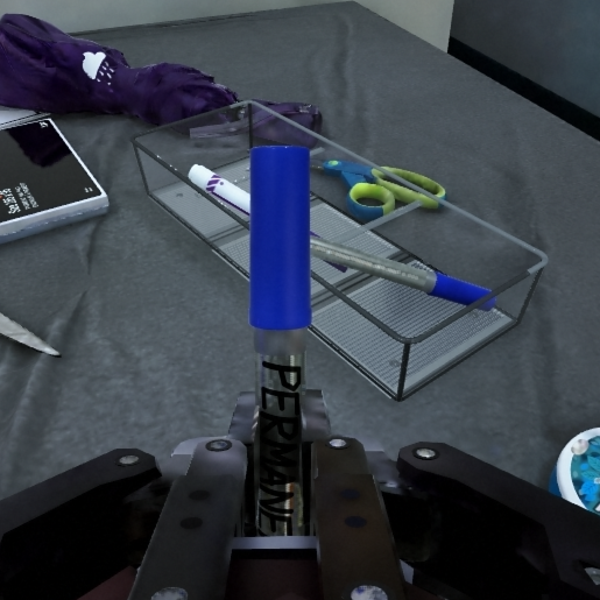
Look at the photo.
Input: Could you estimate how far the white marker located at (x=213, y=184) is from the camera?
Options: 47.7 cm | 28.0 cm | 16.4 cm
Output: 47.7 cm
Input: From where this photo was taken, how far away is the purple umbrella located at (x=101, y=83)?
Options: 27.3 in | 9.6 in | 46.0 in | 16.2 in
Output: 27.3 in
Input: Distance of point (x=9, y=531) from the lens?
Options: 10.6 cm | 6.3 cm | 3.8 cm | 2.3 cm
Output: 10.6 cm
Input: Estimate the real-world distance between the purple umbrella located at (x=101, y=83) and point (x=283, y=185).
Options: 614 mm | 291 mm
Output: 614 mm
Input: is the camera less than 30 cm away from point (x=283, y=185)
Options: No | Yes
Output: Yes
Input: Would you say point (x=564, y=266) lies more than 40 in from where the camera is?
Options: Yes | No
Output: No
